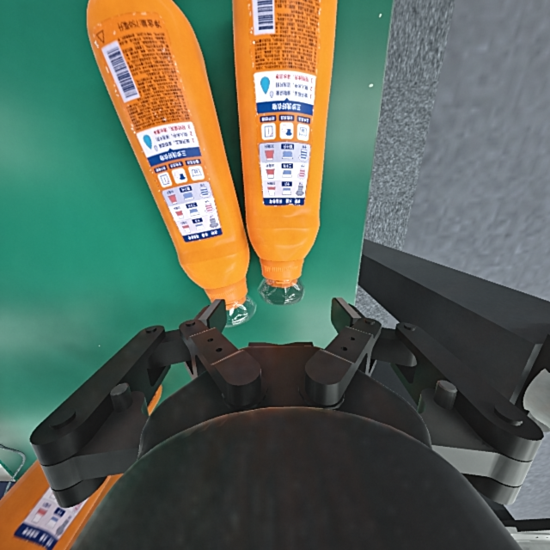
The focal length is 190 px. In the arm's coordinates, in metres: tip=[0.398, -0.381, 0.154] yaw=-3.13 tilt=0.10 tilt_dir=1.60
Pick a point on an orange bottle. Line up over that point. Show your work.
Orange bottle: pixel (290, 98)
Spot straight below the gripper: (277, 277)
Offset right in the image ≈ 0.013 m
Offset up in the image ≈ 0.164 m
Image right, in the arm's axes = (cos(yaw), sin(yaw)) = (cos(-3.13), sin(-3.13)) = (-1.000, -0.012)
Image up, in the arm's axes = (-sin(yaw), cos(yaw)) = (0.012, -1.000)
Move = offset right * image right + offset up * image up = 0.013 * (-1.000, -0.012) + 0.164 * (0.012, -1.000) = (-0.011, -0.164) m
Goal = tip + move = (0.398, -0.381) + (-0.011, -0.164) = (0.387, -0.545) m
Length of the move = sqrt((-0.011)^2 + (-0.164)^2) = 0.164 m
Lined up to begin with (within 0.02 m)? 0.164 >= 0.02, so no
